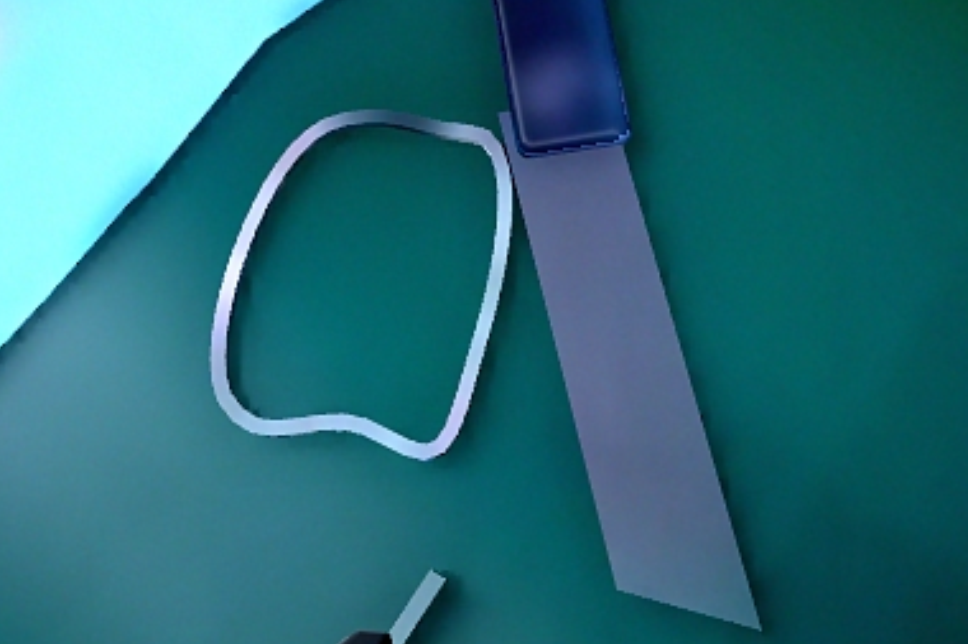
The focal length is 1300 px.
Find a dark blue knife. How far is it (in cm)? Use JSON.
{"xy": [622, 388], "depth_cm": 16.6}
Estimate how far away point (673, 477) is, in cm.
16.3
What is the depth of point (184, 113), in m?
0.176
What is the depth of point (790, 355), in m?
0.171
